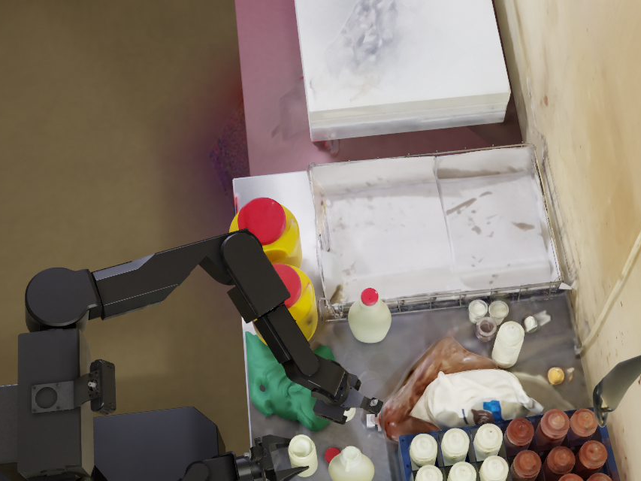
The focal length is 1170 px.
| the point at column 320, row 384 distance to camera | 2.3 m |
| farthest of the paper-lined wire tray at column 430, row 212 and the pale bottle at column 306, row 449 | the paper-lined wire tray |
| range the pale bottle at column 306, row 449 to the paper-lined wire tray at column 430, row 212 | 0.7 m |
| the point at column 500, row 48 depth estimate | 3.0 m |
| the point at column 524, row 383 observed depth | 2.7 m |
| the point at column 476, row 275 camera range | 2.8 m |
